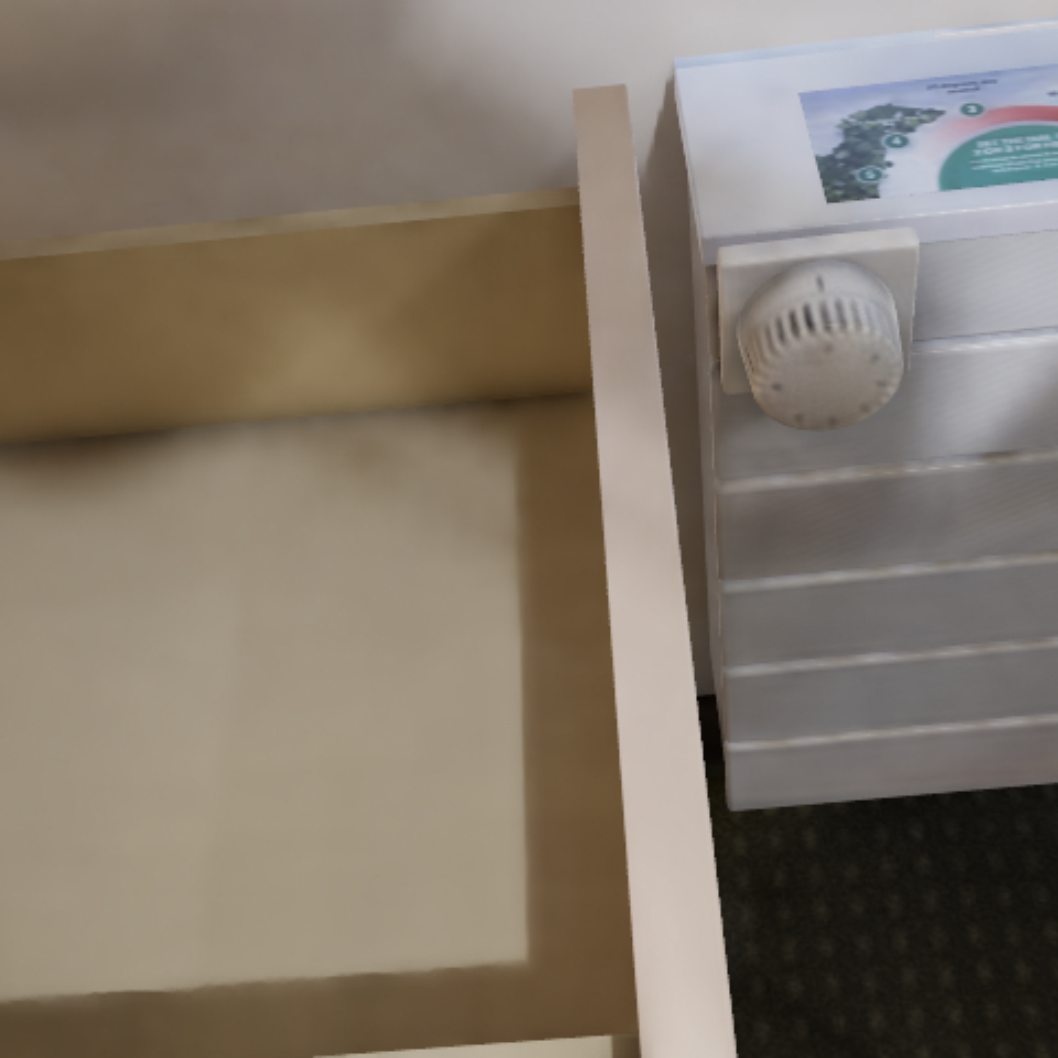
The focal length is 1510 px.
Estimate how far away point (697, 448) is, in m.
0.863
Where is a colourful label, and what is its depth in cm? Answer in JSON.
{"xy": [1003, 148], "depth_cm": 60.6}
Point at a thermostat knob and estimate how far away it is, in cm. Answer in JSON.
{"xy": [849, 338], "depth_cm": 57.0}
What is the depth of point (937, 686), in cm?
82.8
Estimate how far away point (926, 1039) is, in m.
0.978
